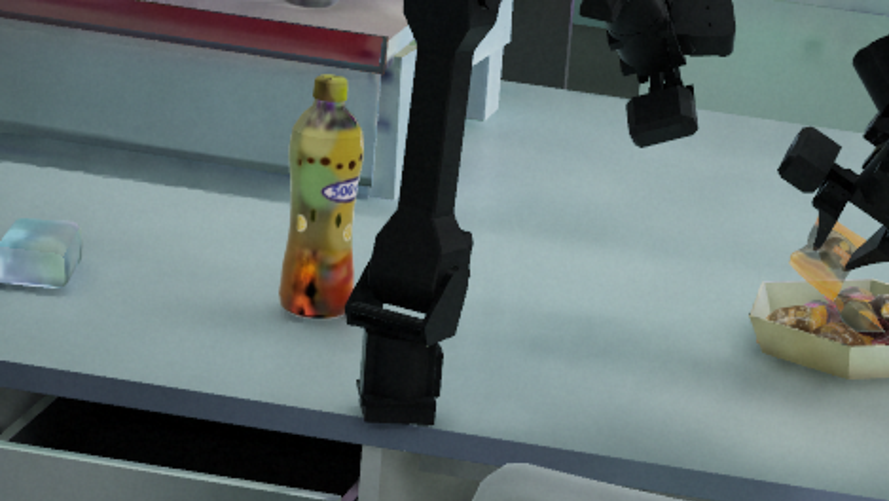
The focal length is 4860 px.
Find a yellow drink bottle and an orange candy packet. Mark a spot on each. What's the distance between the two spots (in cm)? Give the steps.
Yellow drink bottle: at (330, 131), depth ≈ 443.0 cm
Orange candy packet: at (846, 308), depth ≈ 449.0 cm
Gap across the image ≈ 49.9 cm
Depth gap = 449.0 - 443.0 = 6.0 cm
Total distance = √(gap across the image² + depth gap²) = √(49.9² + 6.0²) = 50.3 cm
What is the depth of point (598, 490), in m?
3.631
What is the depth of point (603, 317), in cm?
457.3
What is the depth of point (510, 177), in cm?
501.4
